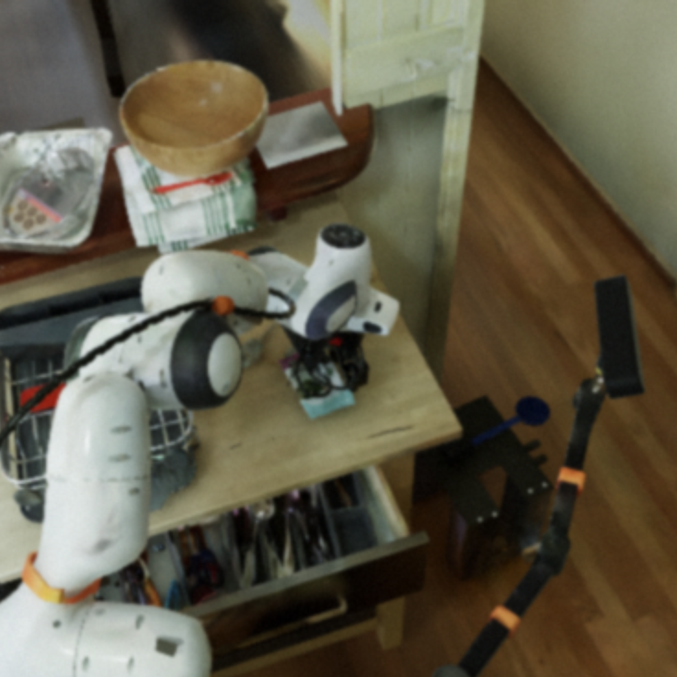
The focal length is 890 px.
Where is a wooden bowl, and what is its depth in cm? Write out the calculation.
Position in the image: (214, 124)
Opposite edges: (119, 119), (266, 119)
Apparent size = 266 - 119 = 147 px
True size ≈ 28.0 cm
Depth = focal length * true size / apparent size = 890 * 28.0 / 147 = 169.5 cm
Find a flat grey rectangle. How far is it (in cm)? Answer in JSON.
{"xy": [297, 138], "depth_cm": 177.8}
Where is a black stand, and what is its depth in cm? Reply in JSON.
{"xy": [475, 538], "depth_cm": 211.7}
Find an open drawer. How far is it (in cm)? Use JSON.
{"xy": [300, 595], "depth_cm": 143.7}
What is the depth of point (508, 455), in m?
2.152
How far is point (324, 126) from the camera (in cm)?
179.3
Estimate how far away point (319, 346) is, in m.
1.407
